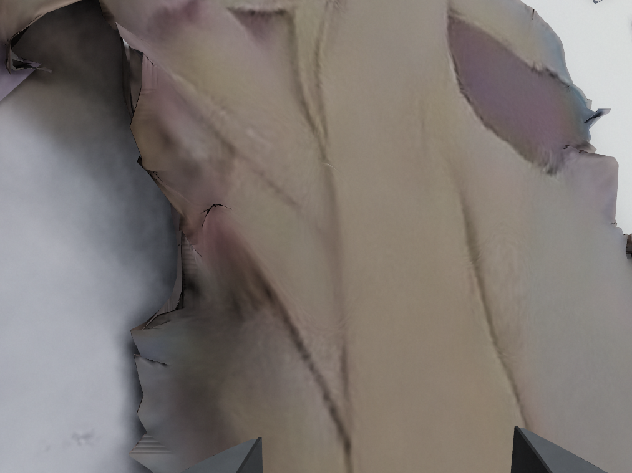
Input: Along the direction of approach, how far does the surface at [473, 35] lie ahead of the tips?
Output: 0.264 metres
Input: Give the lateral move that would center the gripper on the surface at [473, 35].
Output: right by 0.067 metres
